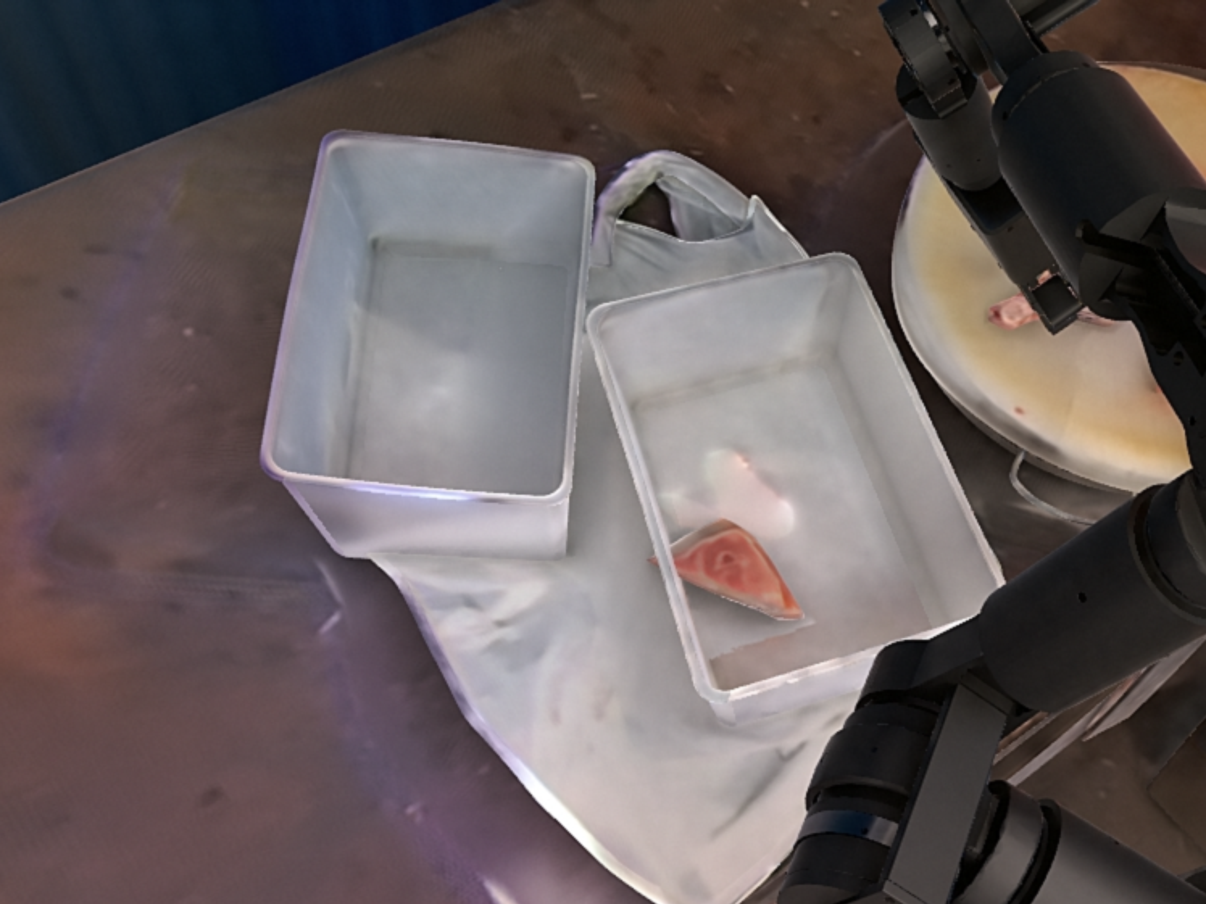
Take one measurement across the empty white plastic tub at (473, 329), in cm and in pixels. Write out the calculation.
Actual size ≈ 20.9 cm
Edges: (278, 337), (580, 365)
Apparent size = √((580 − 278)² + (365 − 337)²) = 303 px
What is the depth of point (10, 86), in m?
1.825
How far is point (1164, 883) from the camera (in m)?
0.800
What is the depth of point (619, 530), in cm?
107.0
